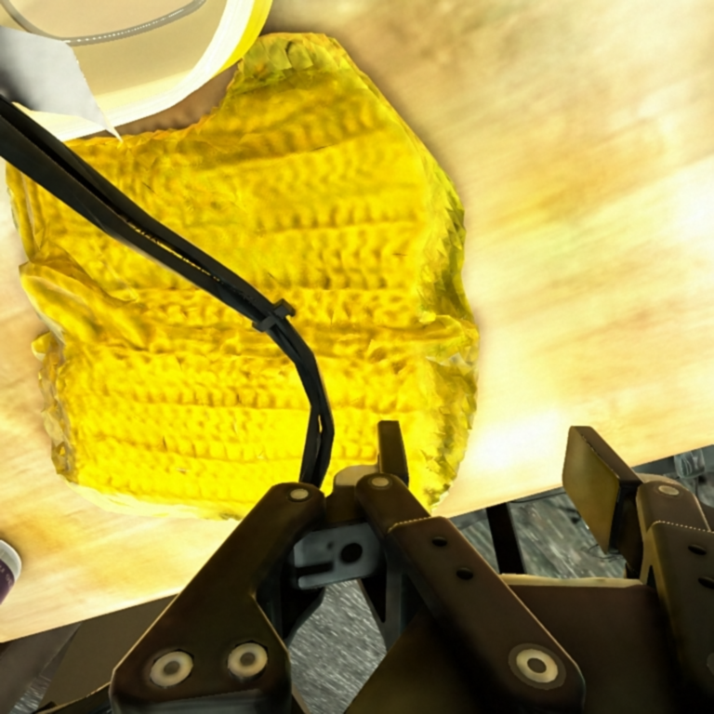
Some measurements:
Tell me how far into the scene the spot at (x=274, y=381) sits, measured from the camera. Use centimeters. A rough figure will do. 21 centimeters
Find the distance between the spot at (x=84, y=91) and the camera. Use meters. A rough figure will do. 0.07 meters
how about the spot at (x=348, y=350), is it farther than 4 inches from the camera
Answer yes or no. yes
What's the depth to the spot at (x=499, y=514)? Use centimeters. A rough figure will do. 115 centimeters
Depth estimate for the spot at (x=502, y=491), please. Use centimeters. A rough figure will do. 25 centimeters
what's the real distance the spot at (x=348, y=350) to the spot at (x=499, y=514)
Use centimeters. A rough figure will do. 107 centimeters
